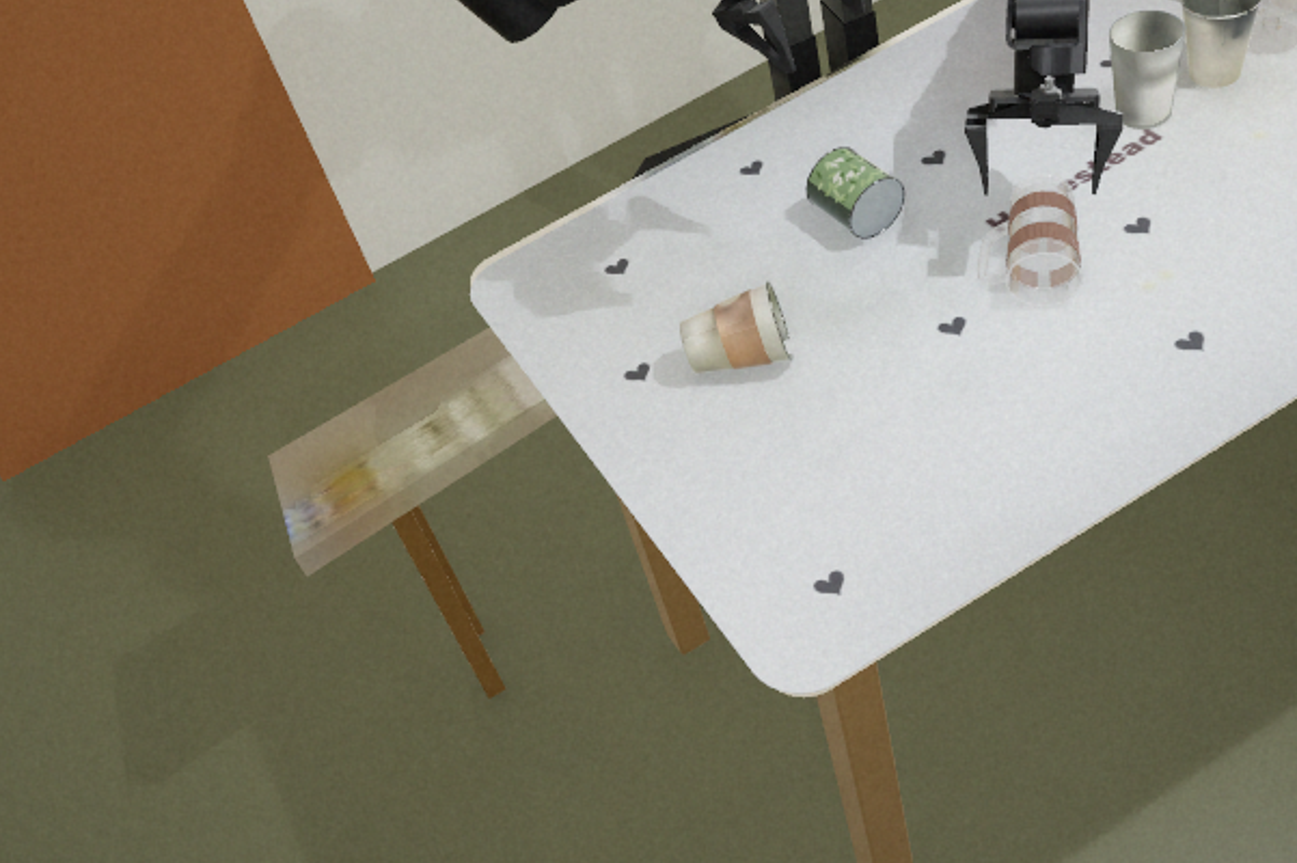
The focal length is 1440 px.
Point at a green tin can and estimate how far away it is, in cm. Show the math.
Pixel: (831, 190)
Edges: (814, 166), (895, 220)
Size in pixels = sqrt((895 - 814)^2 + (220 - 166)^2) = 97 px
Actual size ≈ 10.5 cm
Depth = focal length * actual size / size in pixels = 1440 * 10.5 / 97 = 155.9 cm
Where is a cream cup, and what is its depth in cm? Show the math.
Pixel: (704, 335)
Edges: (723, 300), (745, 368)
Size in pixels = sqrt((745 - 723)^2 + (368 - 300)^2) = 71 px
Actual size ≈ 7.3 cm
Depth = focal length * actual size / size in pixels = 1440 * 7.3 / 71 = 148.1 cm
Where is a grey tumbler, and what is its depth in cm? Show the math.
Pixel: (1153, 59)
Edges: (1147, 10), (1147, 129)
Size in pixels = 129 - 10 = 119 px
Actual size ≈ 12.6 cm
Depth = focal length * actual size / size in pixels = 1440 * 12.6 / 119 = 152.5 cm
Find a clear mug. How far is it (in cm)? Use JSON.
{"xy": [1045, 240], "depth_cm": 140.2}
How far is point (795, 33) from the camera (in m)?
2.06
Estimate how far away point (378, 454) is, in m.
1.86
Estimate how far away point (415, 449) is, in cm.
184.8
